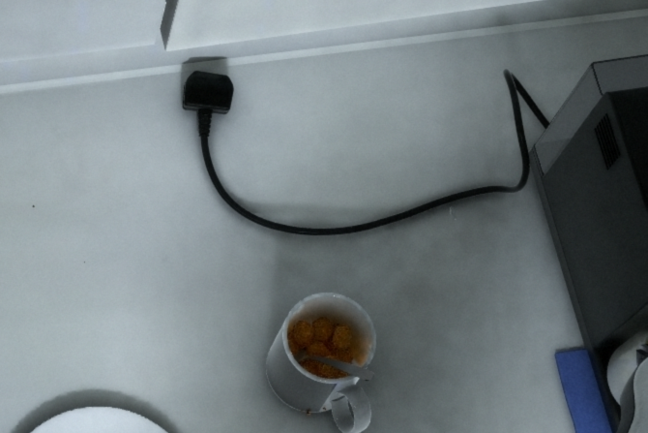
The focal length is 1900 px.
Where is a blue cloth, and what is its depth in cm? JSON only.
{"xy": [585, 405], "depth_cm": 187.9}
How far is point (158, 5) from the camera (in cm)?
118.6
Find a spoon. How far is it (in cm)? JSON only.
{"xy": [353, 369], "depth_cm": 174.9}
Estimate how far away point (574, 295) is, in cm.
191.3
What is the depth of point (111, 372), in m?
1.81
